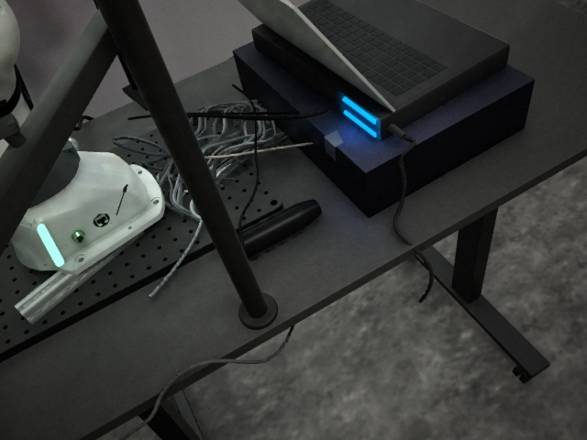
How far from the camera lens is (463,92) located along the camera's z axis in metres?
0.765

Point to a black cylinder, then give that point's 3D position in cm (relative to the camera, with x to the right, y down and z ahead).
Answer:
[299,220], at (0.8, 0.1, 74.3)

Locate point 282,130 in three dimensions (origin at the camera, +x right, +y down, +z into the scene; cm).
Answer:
(-1.8, -15.3, 91.3)

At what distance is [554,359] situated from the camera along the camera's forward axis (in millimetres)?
1579

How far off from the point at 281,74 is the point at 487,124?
33.2 cm

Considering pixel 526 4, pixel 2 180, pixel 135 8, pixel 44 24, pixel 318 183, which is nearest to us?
pixel 2 180

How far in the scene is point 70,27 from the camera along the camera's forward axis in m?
2.334

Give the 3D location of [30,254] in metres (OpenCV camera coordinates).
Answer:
(-0.360, 0.047, 0.729)

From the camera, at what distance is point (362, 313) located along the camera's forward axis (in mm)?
1776

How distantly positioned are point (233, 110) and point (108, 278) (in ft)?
1.221

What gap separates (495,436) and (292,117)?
1.193m

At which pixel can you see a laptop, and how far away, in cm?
(376, 79), 75.3 cm

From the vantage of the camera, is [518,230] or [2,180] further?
[518,230]

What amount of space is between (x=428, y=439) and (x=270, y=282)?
101.0 centimetres

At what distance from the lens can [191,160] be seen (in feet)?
1.532

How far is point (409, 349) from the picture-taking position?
1.667 meters

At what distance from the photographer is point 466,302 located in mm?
1654

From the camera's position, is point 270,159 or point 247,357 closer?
point 270,159

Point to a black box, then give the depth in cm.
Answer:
(444,145), 75.0 cm

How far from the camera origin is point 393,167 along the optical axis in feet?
2.364
